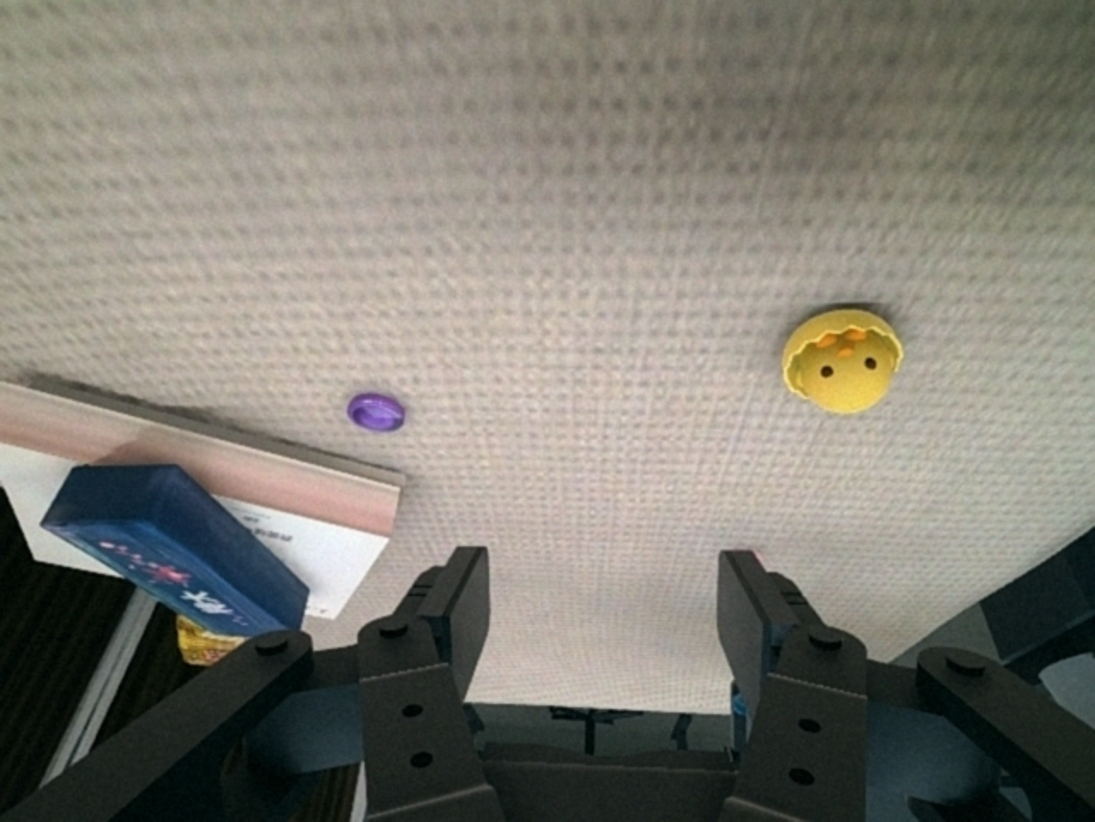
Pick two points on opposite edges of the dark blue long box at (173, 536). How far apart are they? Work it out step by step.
True size ~ 16.6 cm
Edges: (70, 471), (302, 617)
Apparent size = sqrt((302 - 70)**2 + (617 - 471)**2) = 274 px
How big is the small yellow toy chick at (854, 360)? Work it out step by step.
True size ~ 3.5 cm
Edges: (814, 401), (877, 338)
Apparent size = sqrt((877 - 814)**2 + (401 - 338)**2) = 89 px
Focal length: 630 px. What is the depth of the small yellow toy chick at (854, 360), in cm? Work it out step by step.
Depth = focal length * true size / apparent size = 630 * 3.5 / 89 = 24.8 cm
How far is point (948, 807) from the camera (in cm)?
9.2
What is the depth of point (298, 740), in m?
0.099
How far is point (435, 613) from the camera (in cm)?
11.4
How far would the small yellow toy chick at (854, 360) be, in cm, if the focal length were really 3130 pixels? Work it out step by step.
Depth = focal length * true size / apparent size = 3130 * 3.5 / 89 = 123.1 cm
